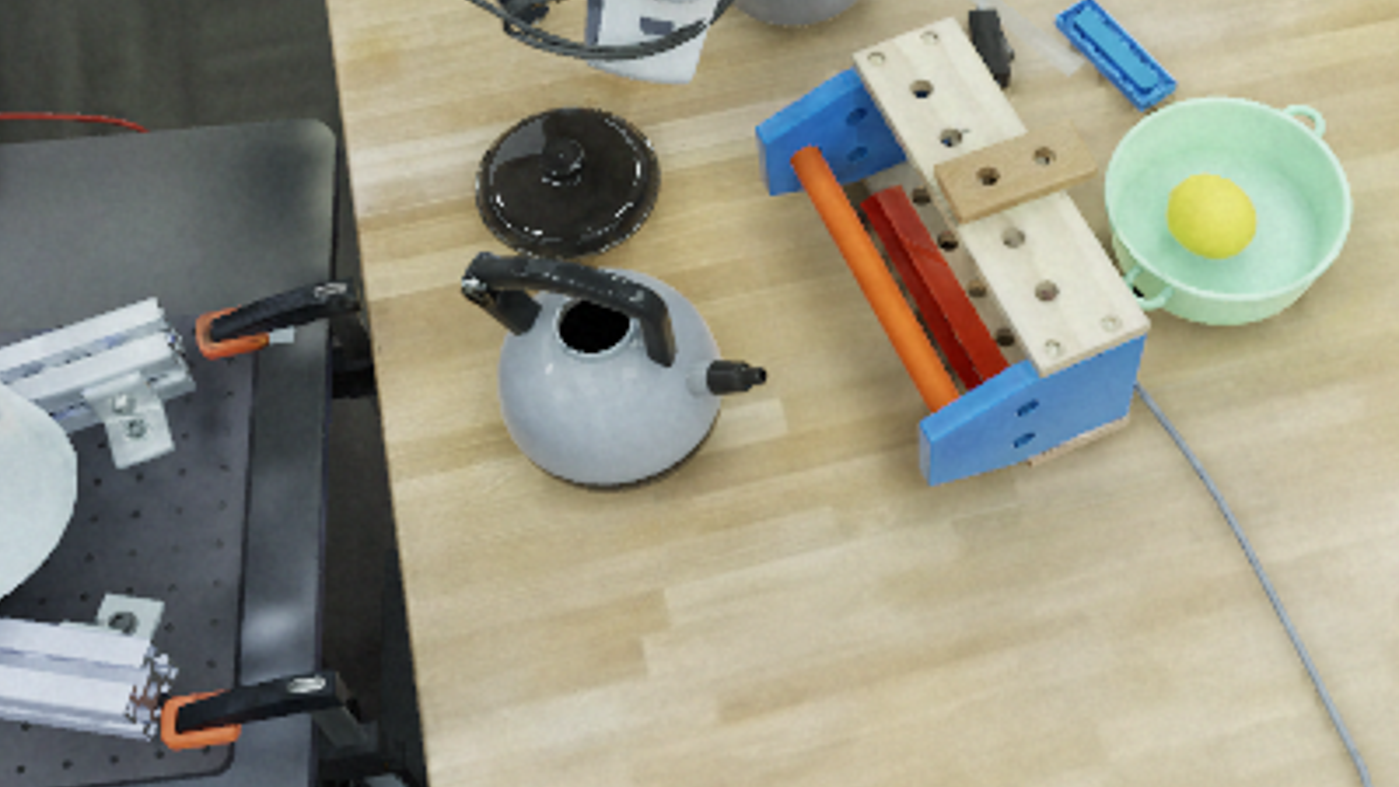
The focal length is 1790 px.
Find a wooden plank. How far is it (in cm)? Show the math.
Pixel: (1064, 155)
Edges: (945, 196), (1087, 146)
Apparent size = sqrt((1087 - 945)**2 + (196 - 146)**2) = 151 px
Actual size ~ 9.2 cm
Distance from the camera = focal length * actual size / apparent size = 1790 * 9.2 / 151 = 109.1 cm
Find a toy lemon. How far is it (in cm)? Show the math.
Pixel: (1222, 229)
Edges: (1168, 206), (1255, 227)
Apparent size = sqrt((1255 - 1168)**2 + (227 - 206)**2) = 89 px
Actual size ~ 5.6 cm
Distance from the camera = focal length * actual size / apparent size = 1790 * 5.6 / 89 = 112.6 cm
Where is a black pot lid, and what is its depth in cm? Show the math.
Pixel: (571, 194)
Edges: (476, 183), (660, 183)
Apparent size = 660 - 476 = 184 px
Actual size ~ 12.1 cm
Distance from the camera = focal length * actual size / apparent size = 1790 * 12.1 / 184 = 117.7 cm
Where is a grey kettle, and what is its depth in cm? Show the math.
Pixel: (582, 407)
Edges: (472, 260), (694, 457)
Apparent size = sqrt((694 - 472)**2 + (457 - 260)**2) = 297 px
Actual size ~ 17.6 cm
Distance from the camera = focal length * actual size / apparent size = 1790 * 17.6 / 297 = 106.1 cm
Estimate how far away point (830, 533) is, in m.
1.08
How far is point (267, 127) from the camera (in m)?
1.22
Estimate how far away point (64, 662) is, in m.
0.99
